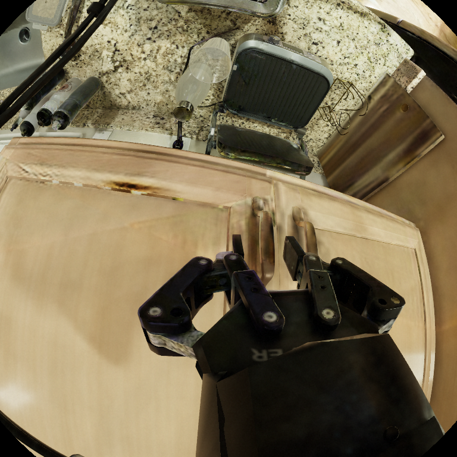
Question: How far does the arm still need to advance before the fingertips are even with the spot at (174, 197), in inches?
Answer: Approximately 2.1 inches.

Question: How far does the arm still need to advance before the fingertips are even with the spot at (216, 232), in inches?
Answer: Approximately 1.6 inches.

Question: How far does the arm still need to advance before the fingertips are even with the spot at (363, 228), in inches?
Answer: Approximately 4.0 inches.

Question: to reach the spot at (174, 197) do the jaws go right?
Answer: No.

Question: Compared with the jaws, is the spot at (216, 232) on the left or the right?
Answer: Left.

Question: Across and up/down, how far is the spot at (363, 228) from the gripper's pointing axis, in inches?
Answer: 7.2 inches to the right, then 0.9 inches down.

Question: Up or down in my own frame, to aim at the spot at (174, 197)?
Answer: Up.

